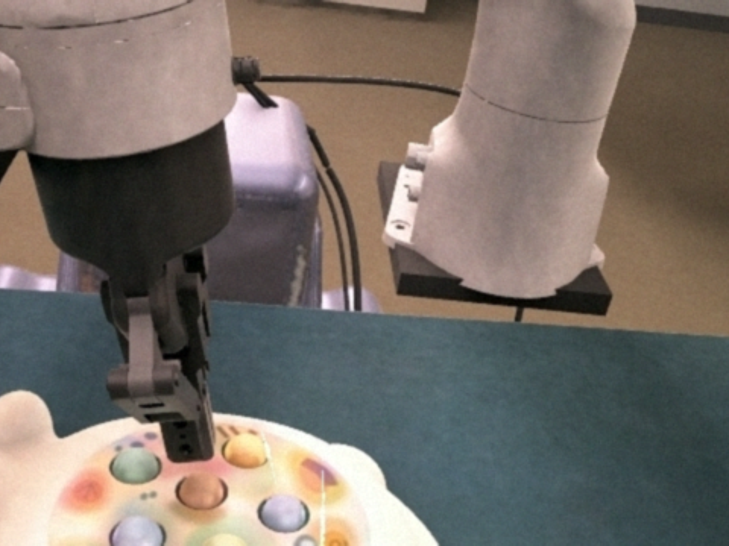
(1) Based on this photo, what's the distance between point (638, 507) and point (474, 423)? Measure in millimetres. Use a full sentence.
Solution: distance from point (638, 507) to point (474, 423) is roughly 111 millimeters
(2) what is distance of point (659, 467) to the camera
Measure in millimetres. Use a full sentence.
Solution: The depth of point (659, 467) is 602 millimeters.
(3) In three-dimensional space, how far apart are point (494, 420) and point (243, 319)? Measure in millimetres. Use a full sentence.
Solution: In the real scene, point (494, 420) and point (243, 319) are separated by 189 millimeters, point to point.
